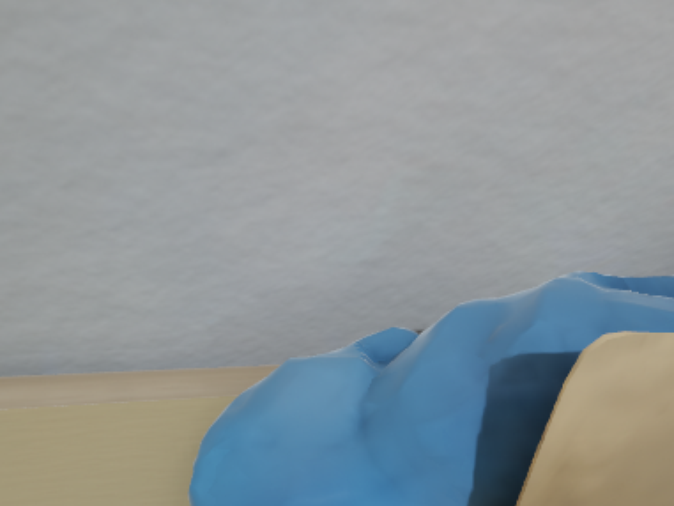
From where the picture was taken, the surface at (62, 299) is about 35cm away.
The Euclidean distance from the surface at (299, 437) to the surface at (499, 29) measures 18cm.
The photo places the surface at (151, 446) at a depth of 34cm.
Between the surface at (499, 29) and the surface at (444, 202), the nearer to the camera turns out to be the surface at (499, 29).
